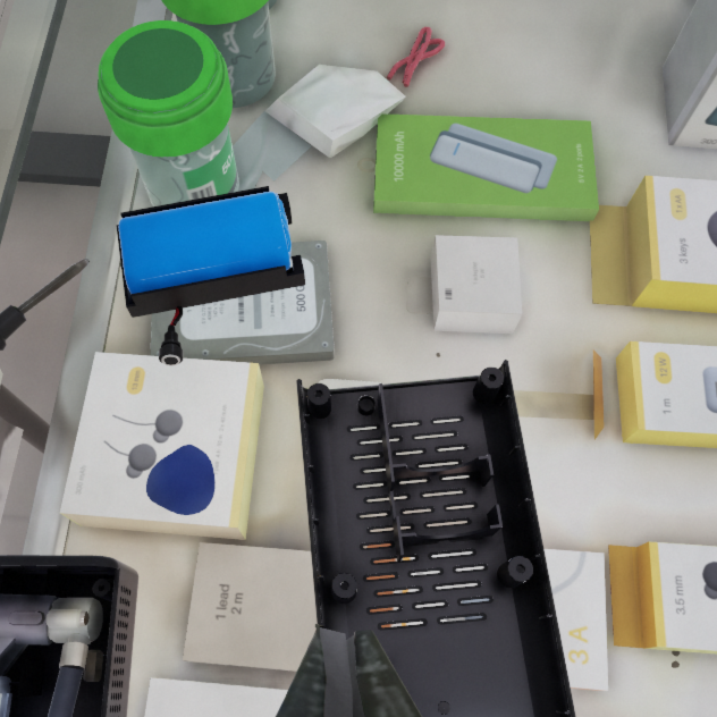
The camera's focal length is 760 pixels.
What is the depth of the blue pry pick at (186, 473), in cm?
29.7
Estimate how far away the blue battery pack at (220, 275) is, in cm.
32.9
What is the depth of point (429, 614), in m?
0.28
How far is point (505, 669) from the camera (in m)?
0.28
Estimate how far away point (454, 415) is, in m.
0.31
